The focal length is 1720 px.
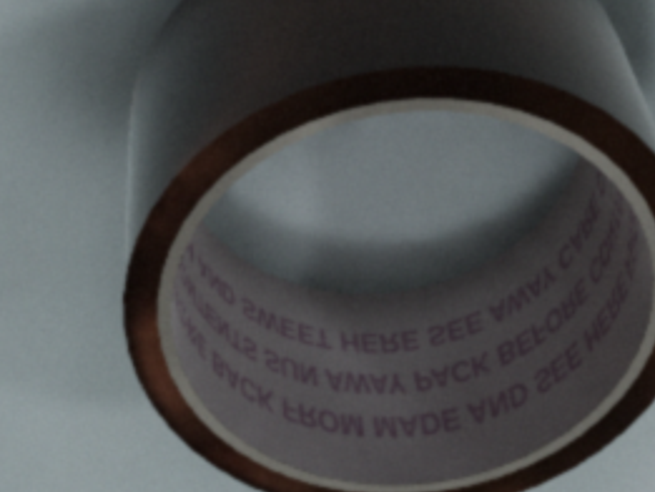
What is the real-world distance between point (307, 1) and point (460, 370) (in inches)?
3.08

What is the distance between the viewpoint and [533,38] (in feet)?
0.806

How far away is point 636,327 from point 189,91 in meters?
0.077

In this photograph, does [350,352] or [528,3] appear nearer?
[528,3]

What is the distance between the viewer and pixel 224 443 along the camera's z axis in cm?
27.2

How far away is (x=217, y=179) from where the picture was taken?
0.241 metres

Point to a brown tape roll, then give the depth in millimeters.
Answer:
(538,362), 290 millimeters

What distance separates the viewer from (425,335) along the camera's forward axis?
0.308m

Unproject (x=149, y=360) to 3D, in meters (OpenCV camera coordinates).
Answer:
(-0.027, 0.017, 0.261)

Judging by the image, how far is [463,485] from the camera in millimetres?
281

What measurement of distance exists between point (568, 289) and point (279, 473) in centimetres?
5.8

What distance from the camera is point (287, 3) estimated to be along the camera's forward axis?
253 mm

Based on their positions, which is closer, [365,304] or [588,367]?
[588,367]

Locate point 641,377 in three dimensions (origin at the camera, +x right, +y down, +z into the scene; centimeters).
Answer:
(4.8, 2.0, 26.9)

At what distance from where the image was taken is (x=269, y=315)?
0.997ft

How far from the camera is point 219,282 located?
29.8cm

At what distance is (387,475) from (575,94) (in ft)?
0.251

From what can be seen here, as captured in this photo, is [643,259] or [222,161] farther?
[643,259]
